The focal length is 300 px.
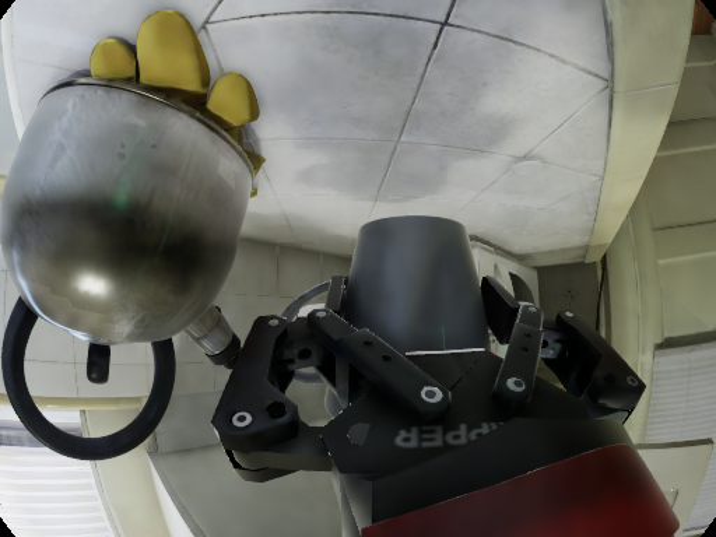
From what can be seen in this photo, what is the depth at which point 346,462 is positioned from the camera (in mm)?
62

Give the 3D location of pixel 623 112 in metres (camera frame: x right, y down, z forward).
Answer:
(0.169, -0.100, 0.120)

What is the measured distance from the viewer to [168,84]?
11.1 centimetres

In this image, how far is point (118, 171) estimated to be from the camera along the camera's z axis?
0.323ft

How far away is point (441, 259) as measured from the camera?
0.135 meters

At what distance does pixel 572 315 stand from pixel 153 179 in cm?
20.1

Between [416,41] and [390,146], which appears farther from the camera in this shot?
[390,146]

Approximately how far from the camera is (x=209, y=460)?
1.086 ft

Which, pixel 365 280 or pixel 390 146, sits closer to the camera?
pixel 365 280

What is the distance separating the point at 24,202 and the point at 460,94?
0.238 m

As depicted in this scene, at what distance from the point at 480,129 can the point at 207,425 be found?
0.517 m

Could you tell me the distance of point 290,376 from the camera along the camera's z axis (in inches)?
4.47

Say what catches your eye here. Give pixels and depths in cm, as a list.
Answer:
- steel kettle (115, 246): 10.2 cm

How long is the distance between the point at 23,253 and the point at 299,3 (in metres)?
0.170

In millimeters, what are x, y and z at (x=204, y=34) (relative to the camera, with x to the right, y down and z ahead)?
(-71, -109, 97)

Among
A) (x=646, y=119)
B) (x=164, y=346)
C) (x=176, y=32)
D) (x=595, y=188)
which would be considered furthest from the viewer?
(x=595, y=188)

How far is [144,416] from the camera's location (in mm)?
174

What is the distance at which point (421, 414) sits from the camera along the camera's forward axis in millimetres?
68
